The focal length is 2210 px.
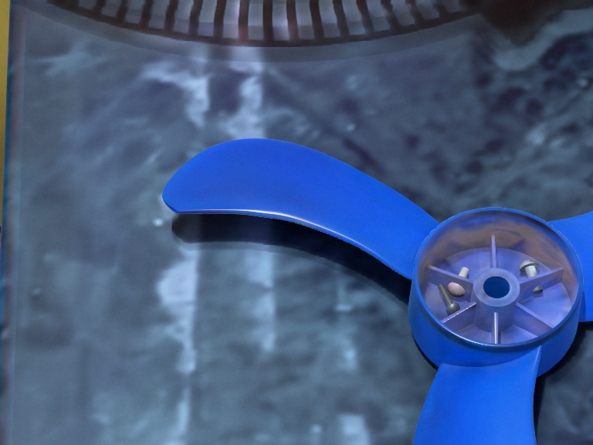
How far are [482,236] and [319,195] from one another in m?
0.052

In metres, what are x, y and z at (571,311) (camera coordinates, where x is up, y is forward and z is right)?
(-0.026, 0.648, 0.081)

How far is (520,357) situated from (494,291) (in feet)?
0.099

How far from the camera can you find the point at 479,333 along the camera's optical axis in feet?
2.189

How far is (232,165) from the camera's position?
684mm

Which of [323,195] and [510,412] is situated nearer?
[510,412]

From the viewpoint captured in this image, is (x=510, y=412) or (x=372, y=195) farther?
(x=372, y=195)

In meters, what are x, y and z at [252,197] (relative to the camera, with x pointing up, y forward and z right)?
(0.008, 0.677, -0.014)

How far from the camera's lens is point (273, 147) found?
69.3 centimetres

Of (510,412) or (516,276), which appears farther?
(516,276)

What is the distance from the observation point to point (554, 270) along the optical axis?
26.42 inches

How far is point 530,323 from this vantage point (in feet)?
2.177

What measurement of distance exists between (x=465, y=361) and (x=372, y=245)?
0.152 ft

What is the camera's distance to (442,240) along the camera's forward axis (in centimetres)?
67.2

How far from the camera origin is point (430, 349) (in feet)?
2.160

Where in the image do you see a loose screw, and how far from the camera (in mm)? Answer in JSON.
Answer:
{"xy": [449, 303], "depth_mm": 669}

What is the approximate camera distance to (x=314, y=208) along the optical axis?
67.5cm
